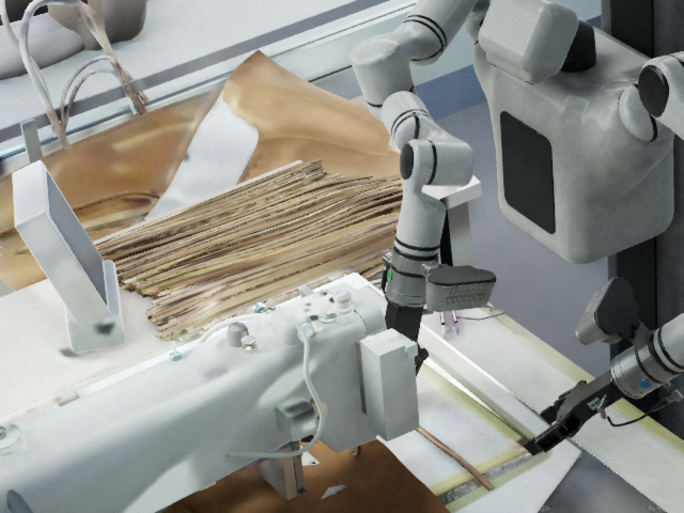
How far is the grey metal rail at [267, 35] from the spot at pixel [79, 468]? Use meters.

Close to 1.43m.

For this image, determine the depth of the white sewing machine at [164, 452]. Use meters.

That's 2.54m.

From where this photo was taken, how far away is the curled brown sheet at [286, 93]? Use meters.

It's 3.69m away.

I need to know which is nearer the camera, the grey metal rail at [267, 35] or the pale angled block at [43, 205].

It looks like the pale angled block is nearer.

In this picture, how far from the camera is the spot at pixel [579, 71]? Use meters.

About 2.96m.

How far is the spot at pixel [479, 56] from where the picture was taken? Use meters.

The depth is 3.08m.

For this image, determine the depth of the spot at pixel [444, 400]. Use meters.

The spot at pixel [444, 400] sits about 2.93m away.

